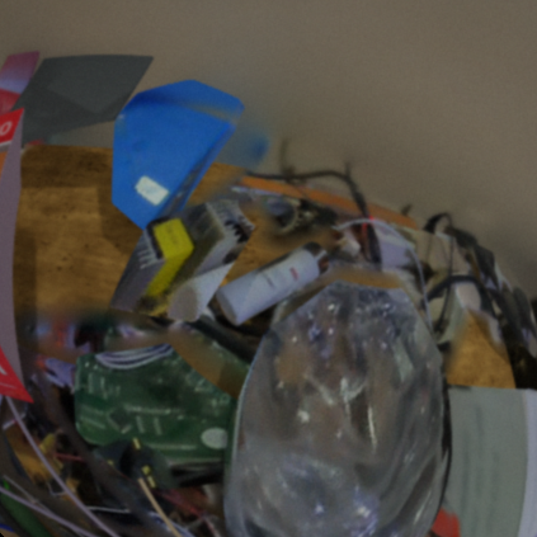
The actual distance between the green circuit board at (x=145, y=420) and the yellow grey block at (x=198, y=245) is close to 4 inches.
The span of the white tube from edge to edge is 1 inch.
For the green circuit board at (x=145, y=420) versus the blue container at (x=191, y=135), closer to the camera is the green circuit board.
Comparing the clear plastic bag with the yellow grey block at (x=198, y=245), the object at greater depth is the yellow grey block.
